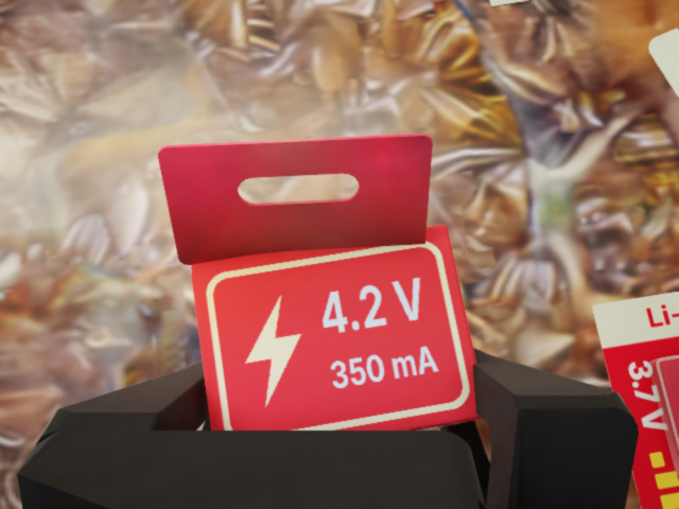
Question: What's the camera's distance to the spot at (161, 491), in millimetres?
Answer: Depth: 117 mm.

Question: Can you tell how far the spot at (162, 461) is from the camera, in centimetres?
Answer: 12.1 cm.

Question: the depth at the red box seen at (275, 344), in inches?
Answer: 6.3 in from the camera.

